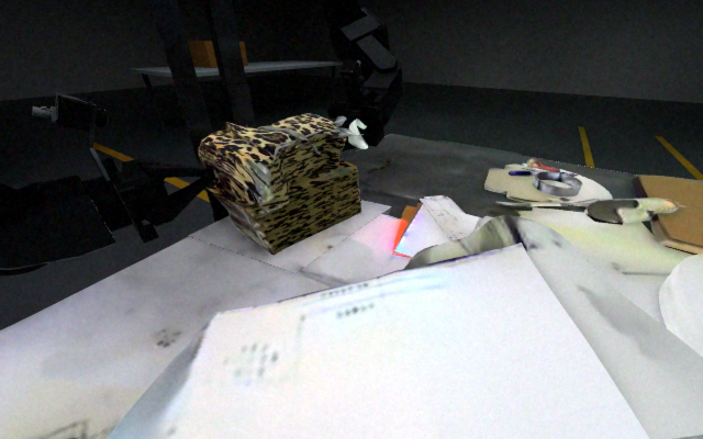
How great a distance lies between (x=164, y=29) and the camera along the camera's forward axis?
48.7 centimetres

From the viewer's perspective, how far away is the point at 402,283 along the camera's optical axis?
0.174 metres

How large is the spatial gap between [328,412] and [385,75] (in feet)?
1.899

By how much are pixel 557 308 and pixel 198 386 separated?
191 mm

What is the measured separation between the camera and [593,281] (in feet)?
0.540

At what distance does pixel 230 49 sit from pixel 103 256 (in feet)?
5.166

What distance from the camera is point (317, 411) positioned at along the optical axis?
0.407 feet

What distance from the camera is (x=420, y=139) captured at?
2.939ft

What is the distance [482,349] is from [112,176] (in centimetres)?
34.8

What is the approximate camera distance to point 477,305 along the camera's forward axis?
0.154m

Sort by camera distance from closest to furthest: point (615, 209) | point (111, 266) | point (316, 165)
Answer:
point (316, 165) → point (615, 209) → point (111, 266)

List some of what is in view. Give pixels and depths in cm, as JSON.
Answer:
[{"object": "white paper sheet", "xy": [312, 247], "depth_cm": 41.1}, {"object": "wavy off-white strip", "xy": [549, 203], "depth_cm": 51.4}]

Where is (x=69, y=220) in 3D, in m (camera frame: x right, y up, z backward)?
(-0.251, 0.000, -0.243)

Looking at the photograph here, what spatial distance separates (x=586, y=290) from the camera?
0.159 metres

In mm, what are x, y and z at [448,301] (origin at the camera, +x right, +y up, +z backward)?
(56, -47, -159)

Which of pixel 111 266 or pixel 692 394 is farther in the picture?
pixel 111 266

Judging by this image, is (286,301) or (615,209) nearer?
(286,301)

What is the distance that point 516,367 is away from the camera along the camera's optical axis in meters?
0.126
